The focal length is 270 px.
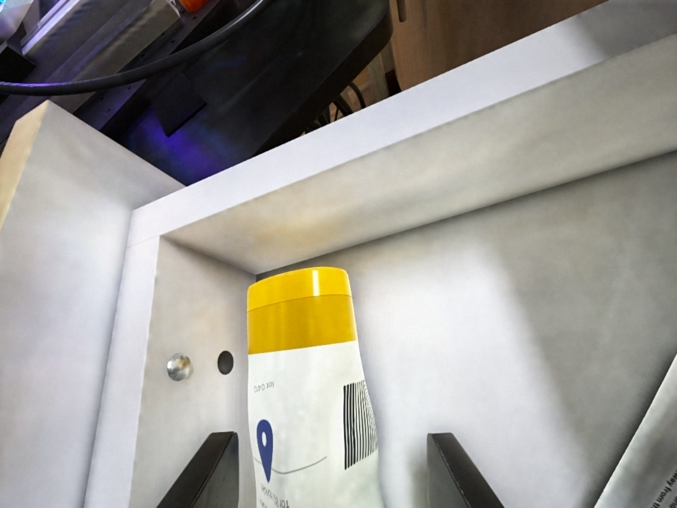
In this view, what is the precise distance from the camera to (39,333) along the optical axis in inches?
2.80

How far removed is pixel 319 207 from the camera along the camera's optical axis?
0.093 meters

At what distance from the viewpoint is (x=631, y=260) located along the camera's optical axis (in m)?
0.088

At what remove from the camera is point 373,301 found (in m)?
0.114

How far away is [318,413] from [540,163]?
104mm

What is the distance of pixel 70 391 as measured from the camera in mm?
73

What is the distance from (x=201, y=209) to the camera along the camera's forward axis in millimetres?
90

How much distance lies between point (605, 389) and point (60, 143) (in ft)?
0.611

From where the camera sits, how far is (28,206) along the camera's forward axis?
7.6 cm

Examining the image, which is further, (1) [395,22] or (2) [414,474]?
(1) [395,22]

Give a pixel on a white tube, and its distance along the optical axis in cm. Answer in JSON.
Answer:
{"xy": [285, 402], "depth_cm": 7.7}

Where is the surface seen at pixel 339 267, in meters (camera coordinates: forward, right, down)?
(0.125, 0.000, 0.006)

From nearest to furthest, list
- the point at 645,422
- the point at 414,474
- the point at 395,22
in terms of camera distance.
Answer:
1. the point at 645,422
2. the point at 414,474
3. the point at 395,22

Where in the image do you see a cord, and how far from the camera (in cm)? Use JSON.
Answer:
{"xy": [249, 18], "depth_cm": 15.4}

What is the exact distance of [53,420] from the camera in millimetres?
69

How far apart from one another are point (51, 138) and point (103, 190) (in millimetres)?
19

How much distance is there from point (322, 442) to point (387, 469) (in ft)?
0.116

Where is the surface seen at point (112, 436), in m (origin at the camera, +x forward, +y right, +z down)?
(0.073, -0.061, 0.049)
